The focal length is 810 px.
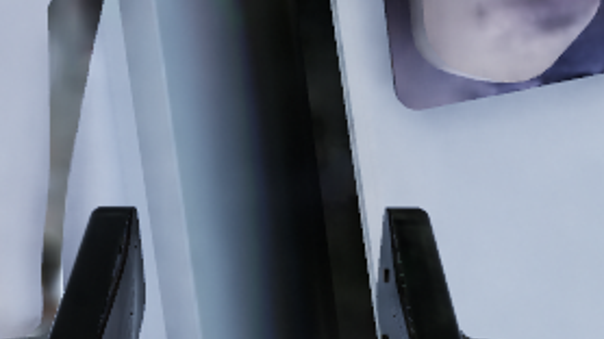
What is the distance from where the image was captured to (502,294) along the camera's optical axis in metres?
0.224

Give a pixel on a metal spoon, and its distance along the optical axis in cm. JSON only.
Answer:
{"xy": [68, 90], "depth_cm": 21.7}

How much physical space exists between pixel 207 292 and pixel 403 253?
6.63 inches

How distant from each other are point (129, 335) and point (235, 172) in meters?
0.256

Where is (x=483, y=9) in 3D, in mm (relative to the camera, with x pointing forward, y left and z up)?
(170, -38, 34)

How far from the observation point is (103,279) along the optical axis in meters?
0.114

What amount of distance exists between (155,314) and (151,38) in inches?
3.33

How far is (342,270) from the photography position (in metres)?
1.162

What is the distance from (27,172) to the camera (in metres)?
0.225

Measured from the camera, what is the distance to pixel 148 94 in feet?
0.825

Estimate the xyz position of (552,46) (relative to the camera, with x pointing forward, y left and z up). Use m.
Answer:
(0.170, -0.053, 0.026)

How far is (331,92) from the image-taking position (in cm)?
112.7

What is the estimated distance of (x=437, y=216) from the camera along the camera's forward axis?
222mm

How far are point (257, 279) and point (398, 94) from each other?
0.698ft

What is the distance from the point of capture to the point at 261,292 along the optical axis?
16.18 inches
